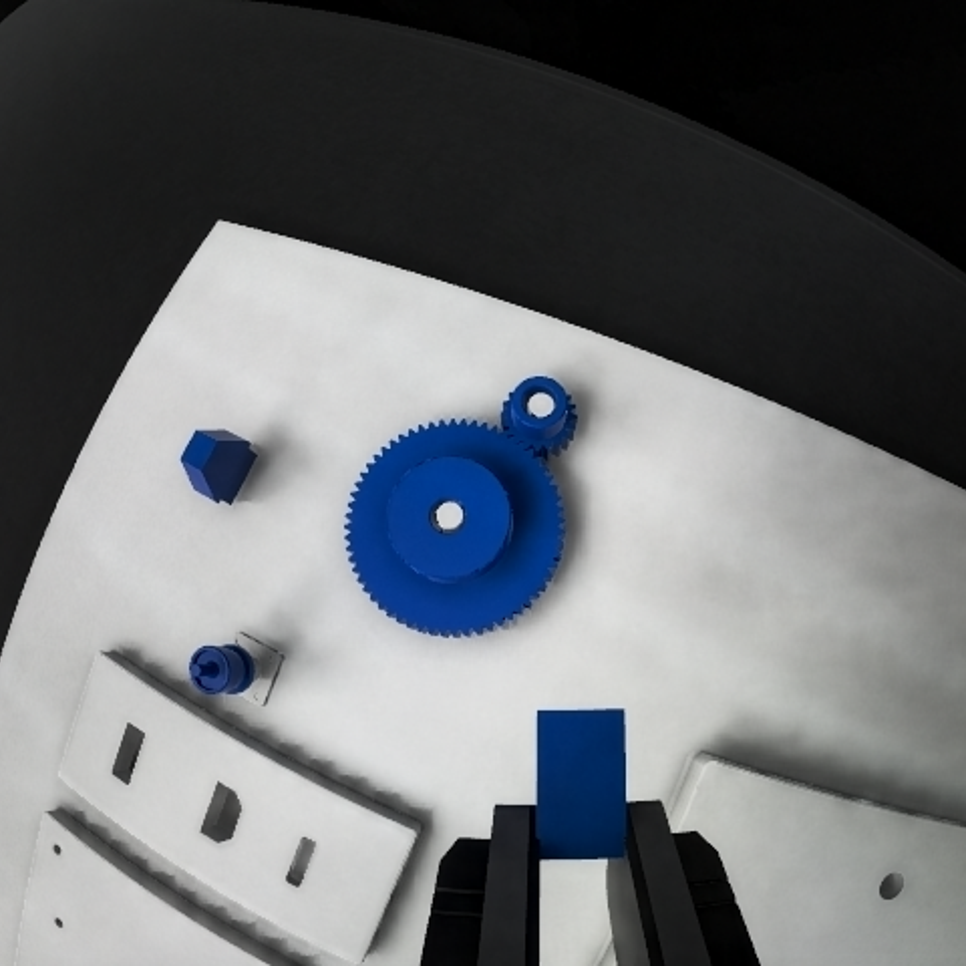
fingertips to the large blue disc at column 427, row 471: 4.4 in
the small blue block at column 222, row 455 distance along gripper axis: 3.9 in
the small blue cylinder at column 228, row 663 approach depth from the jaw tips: 2.6 in
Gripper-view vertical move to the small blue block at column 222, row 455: up
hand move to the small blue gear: left: 0.2 in, up: 2.1 in, forward: 4.1 in
